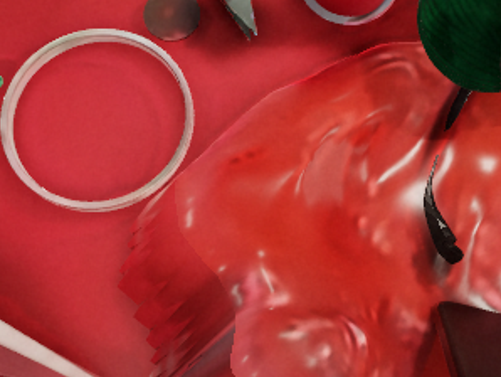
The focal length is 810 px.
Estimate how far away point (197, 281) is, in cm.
32.7
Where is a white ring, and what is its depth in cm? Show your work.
Pixel: (89, 34)
Opposite edges: (0, 120), (193, 120)
Span in pixels = 193 - 0 = 193 px
Physical span ~ 8.4 cm
Depth = focal length * physical span / span in pixels = 810 * 8.4 / 193 = 35.3 cm
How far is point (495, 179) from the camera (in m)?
0.370
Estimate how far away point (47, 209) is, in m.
0.354
